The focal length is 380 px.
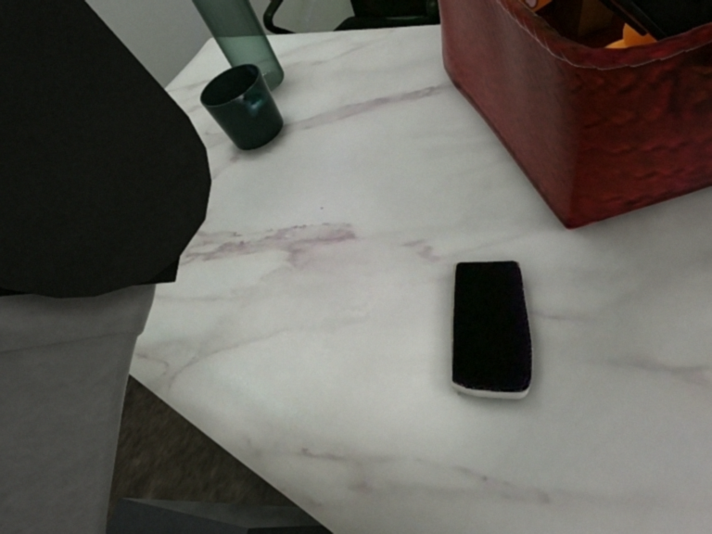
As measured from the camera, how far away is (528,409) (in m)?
0.28

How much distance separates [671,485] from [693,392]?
0.211 ft

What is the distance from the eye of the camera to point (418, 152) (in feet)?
1.53

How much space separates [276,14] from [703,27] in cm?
184.3

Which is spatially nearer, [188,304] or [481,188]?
[481,188]

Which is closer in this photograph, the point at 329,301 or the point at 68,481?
the point at 68,481

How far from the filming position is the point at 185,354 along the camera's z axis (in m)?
0.41

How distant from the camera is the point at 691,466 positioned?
9.47 inches

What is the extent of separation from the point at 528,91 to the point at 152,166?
308 millimetres

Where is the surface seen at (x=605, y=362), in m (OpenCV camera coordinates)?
(0.187, 0.071, 0.286)

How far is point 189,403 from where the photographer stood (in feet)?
1.27

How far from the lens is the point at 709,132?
27.7cm

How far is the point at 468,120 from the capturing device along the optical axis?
469 mm

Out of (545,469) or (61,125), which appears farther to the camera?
(545,469)

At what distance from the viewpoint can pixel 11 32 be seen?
75mm

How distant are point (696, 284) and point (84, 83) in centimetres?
39.0

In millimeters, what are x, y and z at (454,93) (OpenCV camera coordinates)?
(131, -230, 505)
